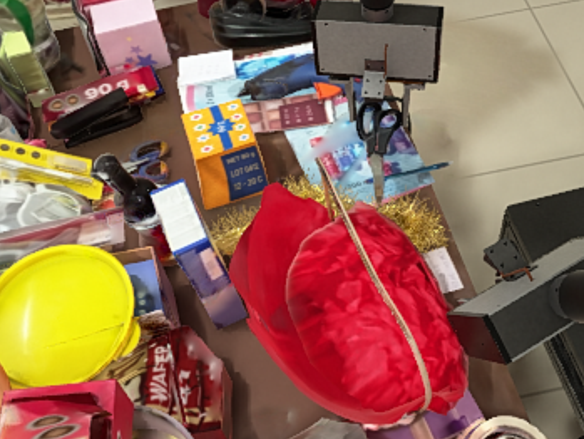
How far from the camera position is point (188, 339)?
2.768 ft

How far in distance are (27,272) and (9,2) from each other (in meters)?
0.523

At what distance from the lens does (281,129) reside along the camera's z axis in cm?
111.7

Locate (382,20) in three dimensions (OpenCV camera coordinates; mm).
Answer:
(105, -230, 823)

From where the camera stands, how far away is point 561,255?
64.3cm

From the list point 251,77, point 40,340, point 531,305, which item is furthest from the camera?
point 251,77

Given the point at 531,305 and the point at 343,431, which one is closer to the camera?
the point at 531,305

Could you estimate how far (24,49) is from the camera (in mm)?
1126

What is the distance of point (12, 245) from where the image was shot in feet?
2.989

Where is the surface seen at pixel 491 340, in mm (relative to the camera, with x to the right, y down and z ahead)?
(163, 99, 585)

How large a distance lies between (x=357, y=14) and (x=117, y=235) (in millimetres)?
389

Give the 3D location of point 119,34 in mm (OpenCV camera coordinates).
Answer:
(-277, -299, 1170)

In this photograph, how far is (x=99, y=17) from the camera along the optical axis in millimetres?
1184

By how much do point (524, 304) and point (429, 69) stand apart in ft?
1.210

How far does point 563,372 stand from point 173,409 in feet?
2.604

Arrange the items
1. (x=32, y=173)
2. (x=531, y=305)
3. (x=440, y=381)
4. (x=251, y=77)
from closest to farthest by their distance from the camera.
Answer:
1. (x=531, y=305)
2. (x=440, y=381)
3. (x=32, y=173)
4. (x=251, y=77)

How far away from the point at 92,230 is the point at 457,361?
45.9 cm

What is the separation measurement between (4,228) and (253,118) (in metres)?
0.399

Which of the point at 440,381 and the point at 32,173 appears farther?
the point at 32,173

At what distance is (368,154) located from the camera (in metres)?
0.939

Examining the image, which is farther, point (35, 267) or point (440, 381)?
point (35, 267)

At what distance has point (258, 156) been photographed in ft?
3.261

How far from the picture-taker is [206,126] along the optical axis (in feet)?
3.257
